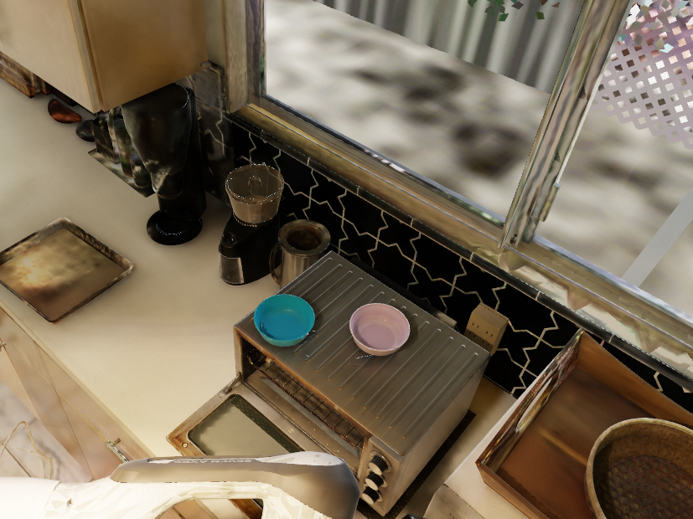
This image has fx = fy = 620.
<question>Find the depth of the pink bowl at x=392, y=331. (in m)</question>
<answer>1.22 m</answer>
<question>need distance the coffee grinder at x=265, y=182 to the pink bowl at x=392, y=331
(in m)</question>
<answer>0.53 m</answer>
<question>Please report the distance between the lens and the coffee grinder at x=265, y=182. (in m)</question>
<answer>1.52 m</answer>
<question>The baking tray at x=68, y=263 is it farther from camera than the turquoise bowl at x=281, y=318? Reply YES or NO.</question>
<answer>YES</answer>
